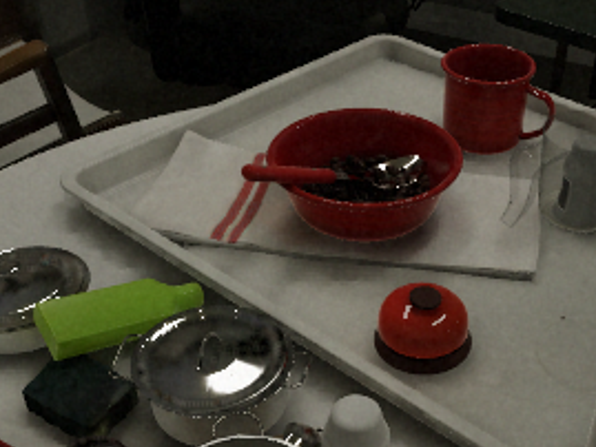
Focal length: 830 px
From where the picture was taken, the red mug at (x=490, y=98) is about 77 cm away.
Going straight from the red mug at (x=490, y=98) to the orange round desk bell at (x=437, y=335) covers 30 cm.
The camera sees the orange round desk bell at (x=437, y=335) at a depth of 55 cm.
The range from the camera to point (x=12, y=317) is 60 cm.
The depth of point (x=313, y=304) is 63 cm.
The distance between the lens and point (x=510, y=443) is 51 cm.
